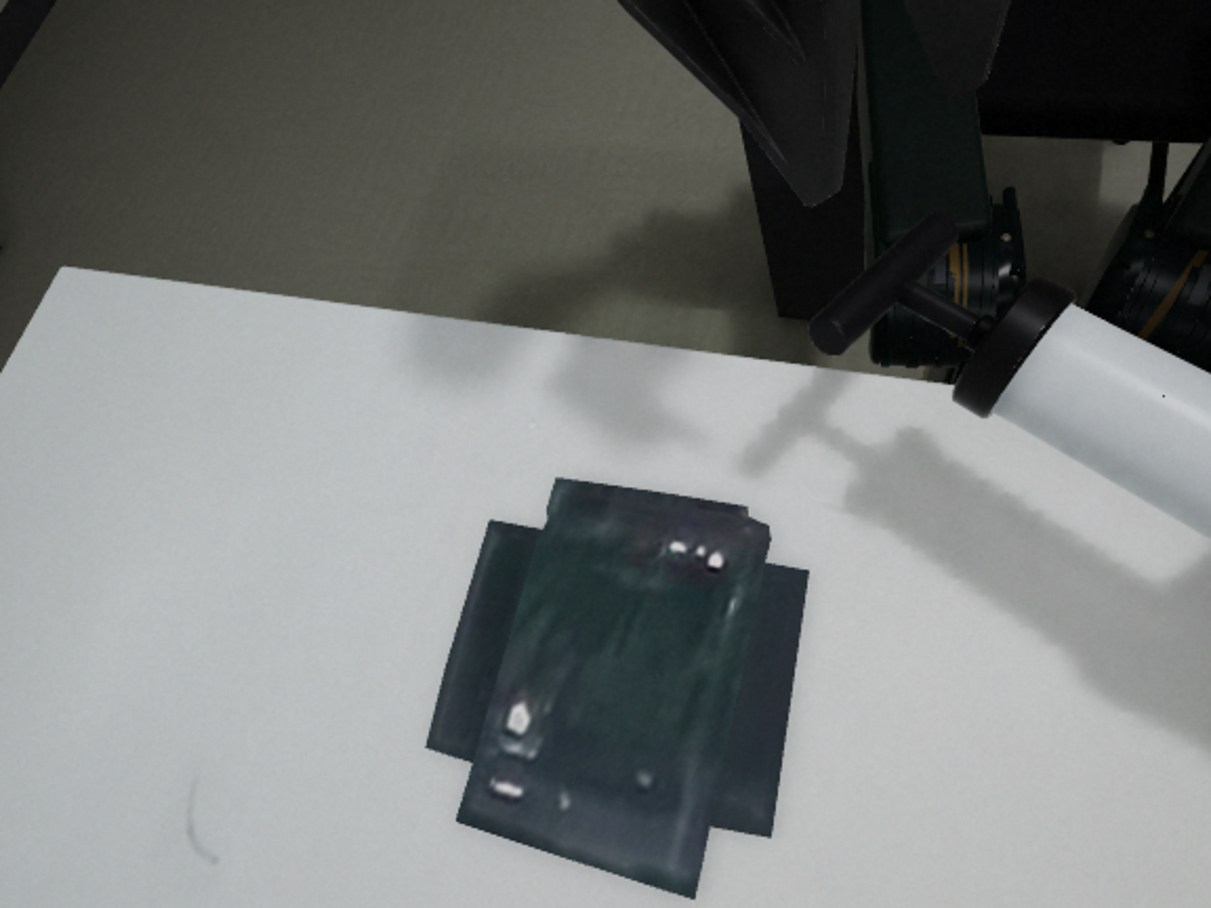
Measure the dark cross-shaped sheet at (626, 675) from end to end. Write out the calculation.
Physical size ≈ 15.0 cm
Opposite edges: (580, 863), (672, 494)
Apparent size = √((672 - 580)² + (863 - 494)²) = 380 px
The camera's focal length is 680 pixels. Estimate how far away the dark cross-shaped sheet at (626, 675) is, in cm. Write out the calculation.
Depth = focal length × physical size / apparent size = 680 × 15.0 / 380 = 26.8 cm
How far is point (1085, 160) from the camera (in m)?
1.10
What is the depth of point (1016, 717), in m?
0.24
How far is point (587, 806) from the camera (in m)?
0.27
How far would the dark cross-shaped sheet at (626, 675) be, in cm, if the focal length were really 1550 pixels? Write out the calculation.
Depth = focal length × physical size / apparent size = 1550 × 15.0 / 380 = 61.2 cm
